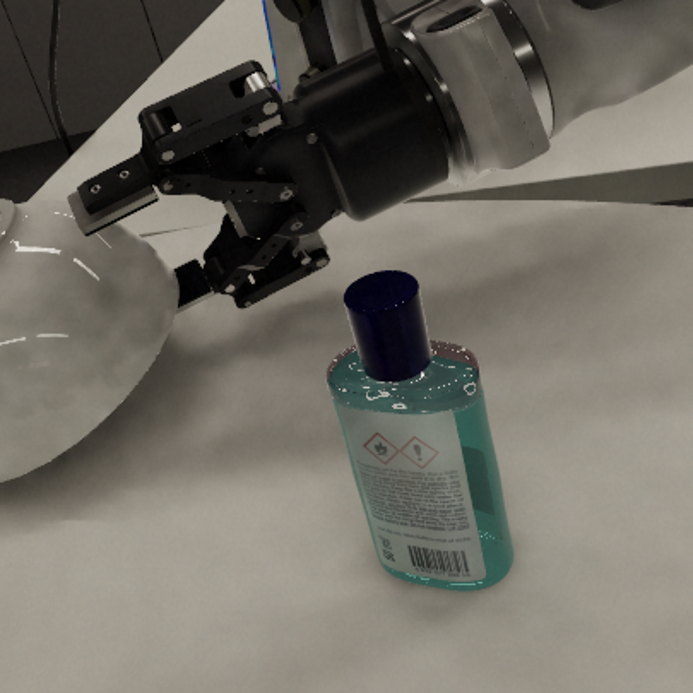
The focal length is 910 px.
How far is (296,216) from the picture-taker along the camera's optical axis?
1.440 feet

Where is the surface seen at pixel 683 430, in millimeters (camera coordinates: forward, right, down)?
(363, 128, 31)

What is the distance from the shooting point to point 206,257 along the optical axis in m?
0.477

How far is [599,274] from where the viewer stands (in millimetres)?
463

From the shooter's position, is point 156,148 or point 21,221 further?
point 21,221

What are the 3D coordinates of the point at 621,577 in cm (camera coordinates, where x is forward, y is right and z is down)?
(31.5, 9.0, 7.5)

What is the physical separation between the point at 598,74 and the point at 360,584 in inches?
9.92

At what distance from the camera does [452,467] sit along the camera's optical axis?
0.290 metres

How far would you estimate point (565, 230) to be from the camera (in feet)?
1.662

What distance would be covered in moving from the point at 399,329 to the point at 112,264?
0.640ft

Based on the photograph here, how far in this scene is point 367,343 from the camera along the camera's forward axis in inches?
10.81

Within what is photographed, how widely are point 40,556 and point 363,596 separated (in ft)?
0.475

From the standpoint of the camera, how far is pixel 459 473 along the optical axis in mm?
292

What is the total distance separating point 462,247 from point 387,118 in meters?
0.130

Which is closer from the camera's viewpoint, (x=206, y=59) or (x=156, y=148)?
(x=156, y=148)

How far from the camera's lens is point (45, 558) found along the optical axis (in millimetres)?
382

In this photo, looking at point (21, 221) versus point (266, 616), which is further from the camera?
point (21, 221)
